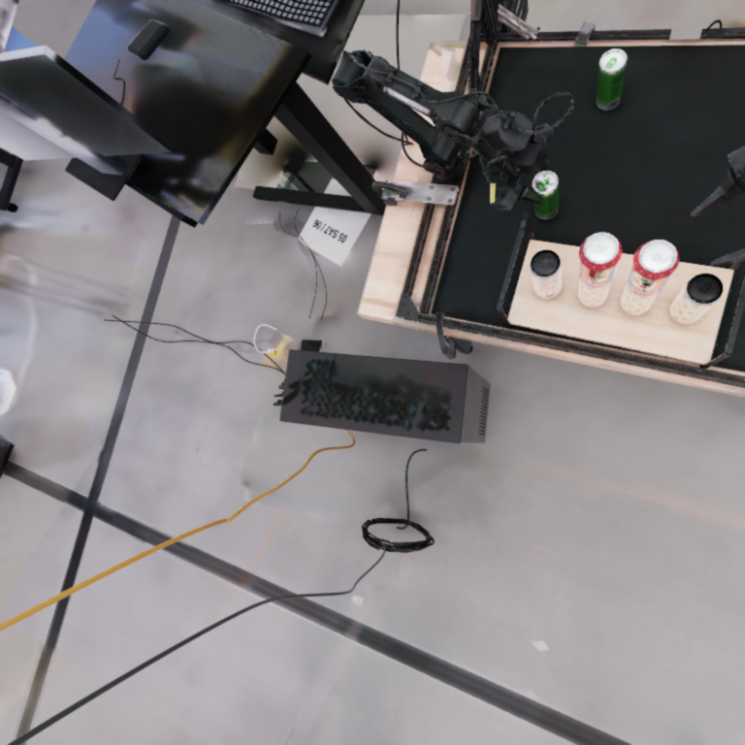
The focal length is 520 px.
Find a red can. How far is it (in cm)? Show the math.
Pixel: (664, 254)
Edge pixels: (632, 258), (671, 277)
Span in pixels = √((671 − 632)² + (277 − 258)²) = 43 px
True span ≈ 6.6 cm
Depth = focal length × true span / span in pixels = 520 × 6.6 / 43 = 79.8 cm
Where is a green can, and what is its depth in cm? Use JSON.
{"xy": [541, 184], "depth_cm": 108.7}
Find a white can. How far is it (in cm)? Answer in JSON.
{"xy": [691, 296], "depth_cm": 90.9}
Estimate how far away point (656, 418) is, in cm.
181.6
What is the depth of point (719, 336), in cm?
105.4
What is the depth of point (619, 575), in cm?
178.8
